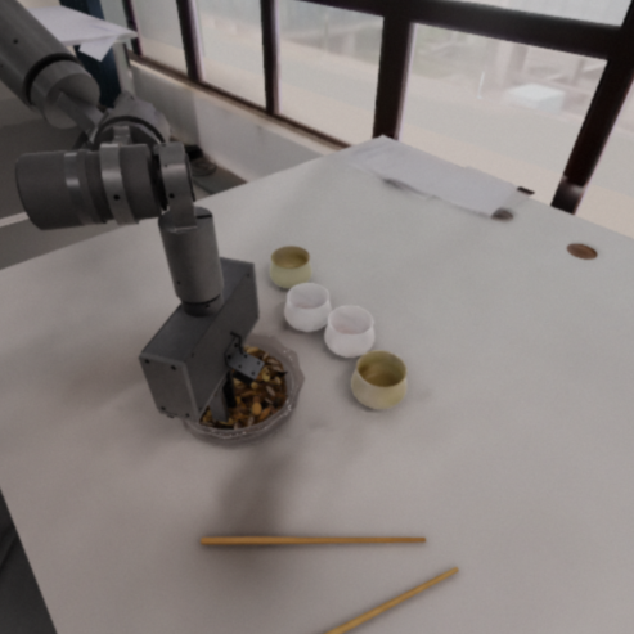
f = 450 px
At what distance from the camera does the clear bowl located at <225, 440> appear (cm)?
about 56.4 cm
Between the wooden chopstick located at <232, 542> and the white paper sheets located at <481, 188>, what's closest to the camera?
the wooden chopstick
Could you check which is nearer to the camera, pixel <623, 484> or pixel <230, 198>?
pixel <623, 484>
How much larger is the depth of pixel <461, 171> than that of pixel <147, 207> (cm)?
about 85.6 cm
Tell me the distance from the viewpoint to pixel <485, 445>. (in cm)
about 58.8 cm
In terms of depth, which comes first from the camera: pixel <111, 358> or pixel <525, 259>?
pixel <111, 358>
